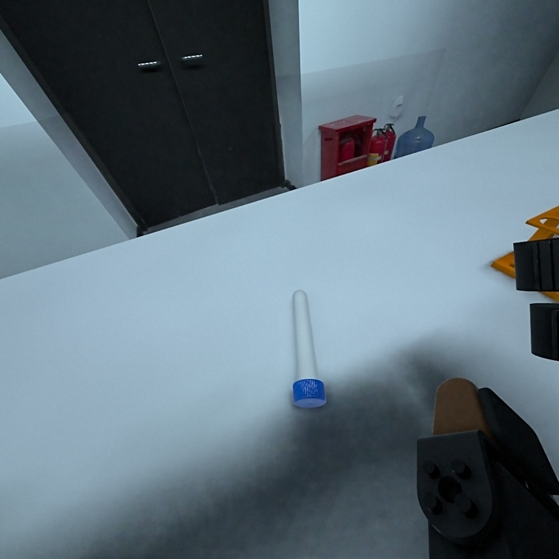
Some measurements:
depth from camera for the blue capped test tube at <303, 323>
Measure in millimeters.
172
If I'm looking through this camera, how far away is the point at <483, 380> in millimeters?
143
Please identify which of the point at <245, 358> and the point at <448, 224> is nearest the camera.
point at <245, 358>
